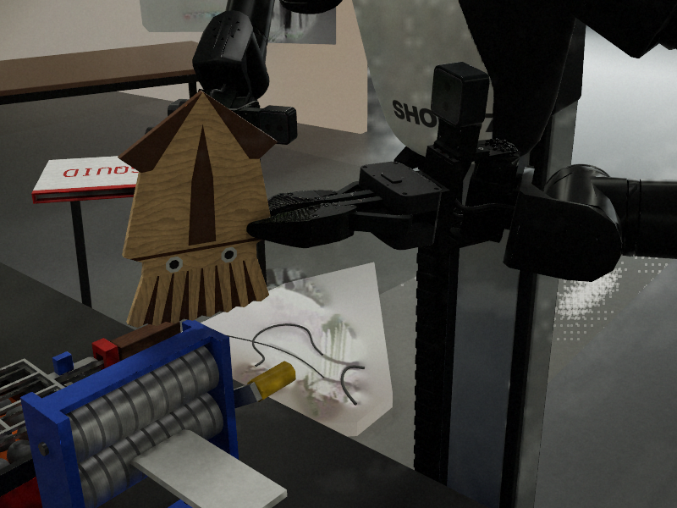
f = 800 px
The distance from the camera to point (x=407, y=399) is 254.9 cm.
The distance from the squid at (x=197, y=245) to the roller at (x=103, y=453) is 18.0 cm.
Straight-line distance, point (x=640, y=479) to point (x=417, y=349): 116.4 cm.
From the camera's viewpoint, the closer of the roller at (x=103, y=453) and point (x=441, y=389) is the roller at (x=103, y=453).
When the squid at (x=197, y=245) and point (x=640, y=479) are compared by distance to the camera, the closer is the squid at (x=197, y=245).
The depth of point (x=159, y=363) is 64.5 cm.
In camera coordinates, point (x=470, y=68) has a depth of 70.7 cm.
